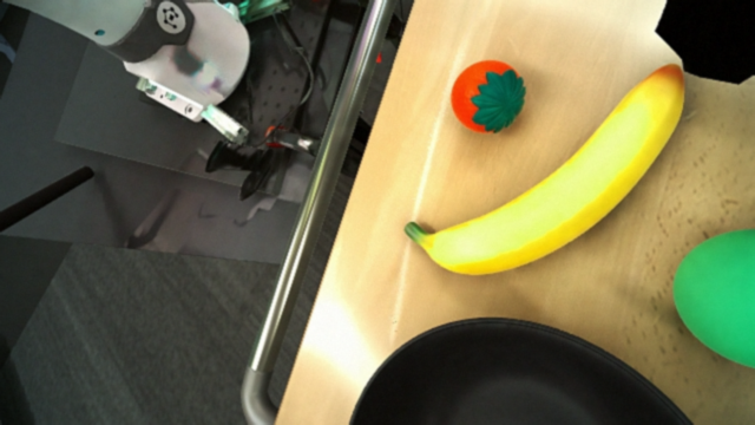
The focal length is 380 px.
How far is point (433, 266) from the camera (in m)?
0.265
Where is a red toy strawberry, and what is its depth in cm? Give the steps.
Position in the image: (494, 103)
Edges: (450, 96), (524, 96)
Span in pixels = 524 - 450 = 74 px
Real span ~ 4.5 cm
Distance from the camera = focal length * real span / span in pixels = 380 * 4.5 / 74 = 23.1 cm
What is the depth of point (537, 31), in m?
0.263
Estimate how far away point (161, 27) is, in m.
0.445
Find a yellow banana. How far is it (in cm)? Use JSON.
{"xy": [612, 167], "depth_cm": 19.7}
